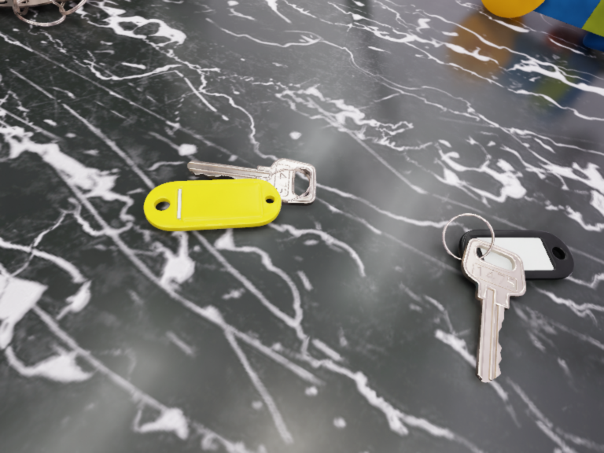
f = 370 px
<question>Could you figure out which of the spot at pixel x=502, y=121 and the spot at pixel x=291, y=401 is farther away?</question>
<answer>The spot at pixel x=502, y=121</answer>
<question>Please tell me whether the ring-edged oval disc at x=12, y=5 or the spot at pixel x=576, y=249 is farther from the camera.</question>
<answer>The ring-edged oval disc at x=12, y=5</answer>
<question>Tell me the distance between the camera and the spot at pixel x=430, y=121. Roughly is fine.</question>
<answer>0.20 m</answer>
<question>How long would a straight line from the ring-edged oval disc at x=12, y=5 to the spot at pixel x=291, y=401 be? Roughly is fine.</question>
<answer>0.23 m</answer>
<question>Could you estimate how far the spot at pixel x=530, y=101 is from the camera? Roughly is fine.</question>
<answer>0.22 m</answer>
<question>How far are the spot at pixel x=530, y=101 and the spot at pixel x=547, y=303 from each other? Roughly is fine.</question>
<answer>0.14 m</answer>
<question>Depth to the spot at pixel x=423, y=374, please. Roughly is fine.</question>
<answer>0.12 m</answer>
